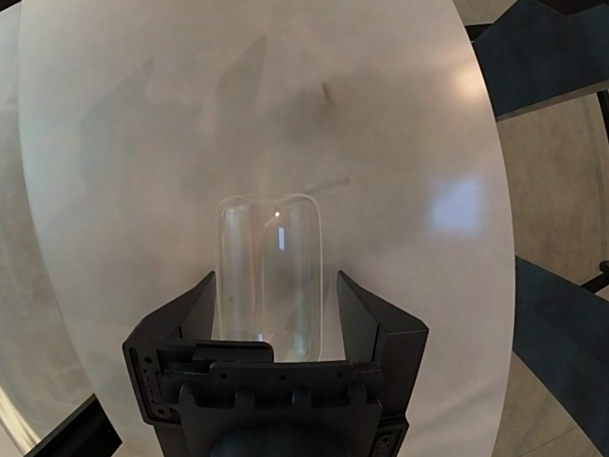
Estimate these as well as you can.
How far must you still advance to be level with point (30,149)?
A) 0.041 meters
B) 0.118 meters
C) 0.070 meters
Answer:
C
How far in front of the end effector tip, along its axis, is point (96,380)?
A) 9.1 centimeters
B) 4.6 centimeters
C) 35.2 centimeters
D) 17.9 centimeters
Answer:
B
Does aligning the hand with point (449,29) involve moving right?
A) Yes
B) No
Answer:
A
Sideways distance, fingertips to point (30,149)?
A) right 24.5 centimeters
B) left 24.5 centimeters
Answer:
B
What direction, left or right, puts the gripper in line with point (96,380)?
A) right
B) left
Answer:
B
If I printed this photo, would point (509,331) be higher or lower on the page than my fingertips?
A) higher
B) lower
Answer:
B
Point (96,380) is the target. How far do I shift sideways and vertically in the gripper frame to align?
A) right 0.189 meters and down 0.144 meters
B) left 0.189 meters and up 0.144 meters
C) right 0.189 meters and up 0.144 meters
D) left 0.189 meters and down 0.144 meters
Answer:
D
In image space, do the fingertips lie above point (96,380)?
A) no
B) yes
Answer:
B
